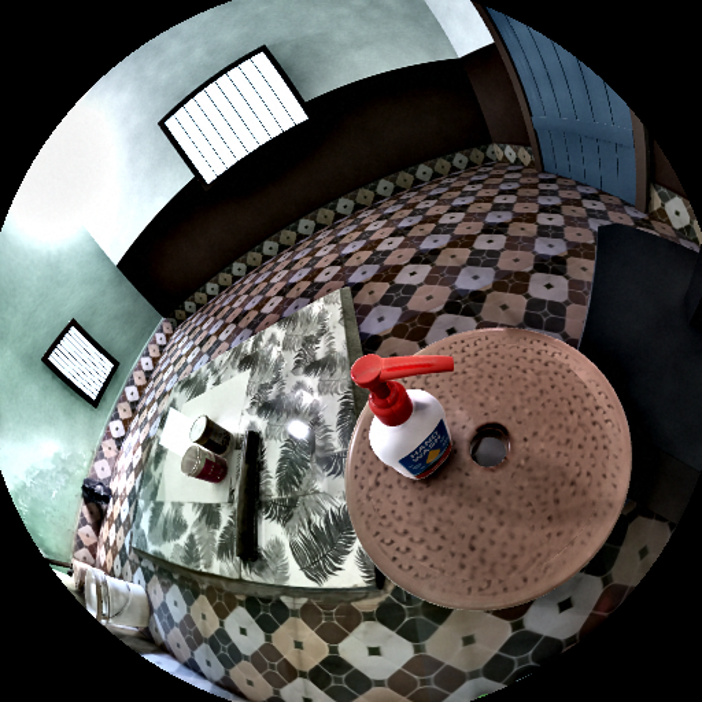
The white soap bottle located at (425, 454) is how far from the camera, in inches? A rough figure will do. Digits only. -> 7
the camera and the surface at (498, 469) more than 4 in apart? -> yes
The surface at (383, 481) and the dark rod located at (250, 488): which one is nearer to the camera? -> surface at (383, 481)
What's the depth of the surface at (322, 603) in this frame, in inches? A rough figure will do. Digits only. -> 15
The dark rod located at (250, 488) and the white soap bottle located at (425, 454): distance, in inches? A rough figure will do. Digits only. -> 26
